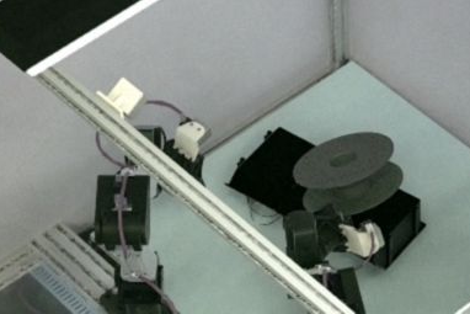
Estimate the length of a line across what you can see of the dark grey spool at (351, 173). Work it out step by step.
Physical size ≈ 16.2 cm
Opposite edges: (307, 188), (389, 161)
Size in the image = √((389 − 307)² + (188 − 161)²) = 86 px
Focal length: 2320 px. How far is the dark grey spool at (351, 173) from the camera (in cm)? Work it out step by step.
Distance from the camera = focal length × physical size / size in the image = 2320 × 16.2 / 86 = 437.0 cm
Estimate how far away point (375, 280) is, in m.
4.470
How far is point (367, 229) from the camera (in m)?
4.243
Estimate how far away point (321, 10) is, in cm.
481.9
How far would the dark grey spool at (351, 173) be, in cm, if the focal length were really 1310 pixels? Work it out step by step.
Distance from the camera = focal length × physical size / size in the image = 1310 × 16.2 / 86 = 246.8 cm
